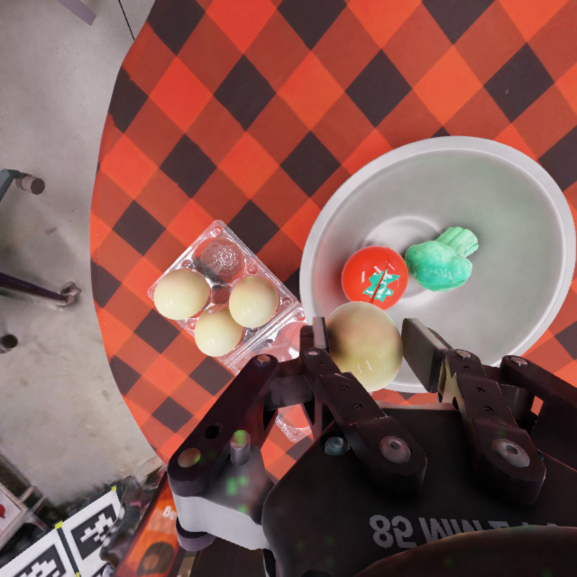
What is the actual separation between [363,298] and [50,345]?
57.68 inches

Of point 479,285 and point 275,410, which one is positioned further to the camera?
point 479,285

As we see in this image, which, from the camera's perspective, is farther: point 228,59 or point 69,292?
point 69,292

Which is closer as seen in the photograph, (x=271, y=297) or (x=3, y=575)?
(x=271, y=297)

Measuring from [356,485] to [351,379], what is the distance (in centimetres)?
3.4

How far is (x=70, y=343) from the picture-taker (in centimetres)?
123.2

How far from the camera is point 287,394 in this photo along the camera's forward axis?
11.7 centimetres

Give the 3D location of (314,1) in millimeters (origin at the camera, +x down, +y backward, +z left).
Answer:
(-224, -230, -20)

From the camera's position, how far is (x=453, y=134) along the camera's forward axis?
0.254 m

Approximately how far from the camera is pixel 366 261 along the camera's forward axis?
251 mm

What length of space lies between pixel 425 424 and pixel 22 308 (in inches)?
61.73

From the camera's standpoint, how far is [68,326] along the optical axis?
1206 mm

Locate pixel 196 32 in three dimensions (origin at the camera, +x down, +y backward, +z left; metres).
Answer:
(-0.208, -0.241, 0.075)

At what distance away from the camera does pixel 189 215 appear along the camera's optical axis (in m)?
0.288

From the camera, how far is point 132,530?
3.927 ft

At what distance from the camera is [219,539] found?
4.248 ft

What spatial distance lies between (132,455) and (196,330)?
153.3 cm
